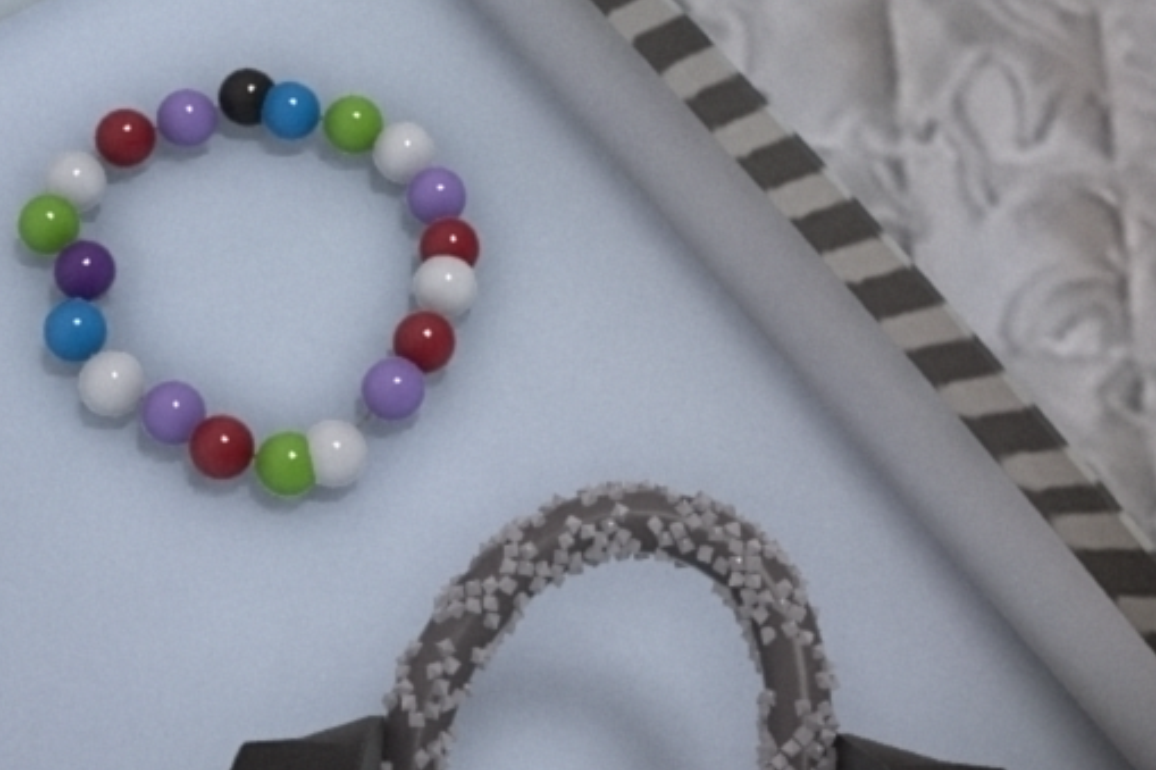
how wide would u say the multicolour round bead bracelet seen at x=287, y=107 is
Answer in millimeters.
approx. 68 millimeters
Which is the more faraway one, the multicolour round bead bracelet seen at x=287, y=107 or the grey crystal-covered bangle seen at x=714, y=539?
the multicolour round bead bracelet
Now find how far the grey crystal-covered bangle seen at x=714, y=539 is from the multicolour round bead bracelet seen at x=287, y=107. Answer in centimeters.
approx. 11.0 centimeters
